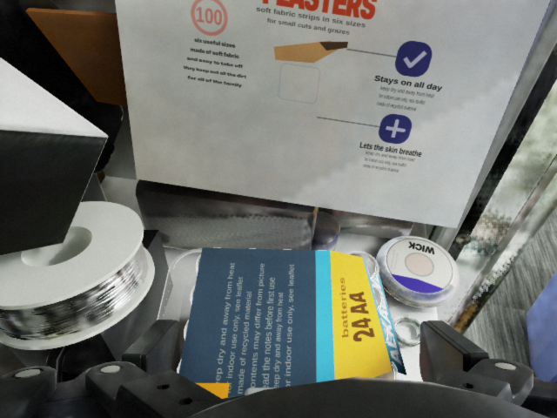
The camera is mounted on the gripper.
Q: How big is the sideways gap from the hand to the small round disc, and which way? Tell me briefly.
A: Best guess: 6.6 cm right.
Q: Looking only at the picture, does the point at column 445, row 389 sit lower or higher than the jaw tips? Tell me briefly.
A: In the picture, the point at column 445, row 389 appears lower than the jaw tips.
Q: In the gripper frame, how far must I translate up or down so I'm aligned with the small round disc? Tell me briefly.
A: Around 1.3 cm up, I think.
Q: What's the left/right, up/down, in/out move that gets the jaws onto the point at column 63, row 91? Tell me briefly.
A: 10.5 cm left, 10.1 cm up and 2.7 cm forward in the hand's frame.
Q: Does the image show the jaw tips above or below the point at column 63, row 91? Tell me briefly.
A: The jaw tips appear below the point at column 63, row 91 in the image.
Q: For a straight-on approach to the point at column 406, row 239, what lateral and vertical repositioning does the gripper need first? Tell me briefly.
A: About 6.2 cm right and 3.1 cm up.
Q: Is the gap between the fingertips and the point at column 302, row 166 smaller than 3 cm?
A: no
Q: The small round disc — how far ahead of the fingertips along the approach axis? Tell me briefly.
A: 4.8 cm ahead.
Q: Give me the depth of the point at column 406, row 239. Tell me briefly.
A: I'd say 23.2 cm.
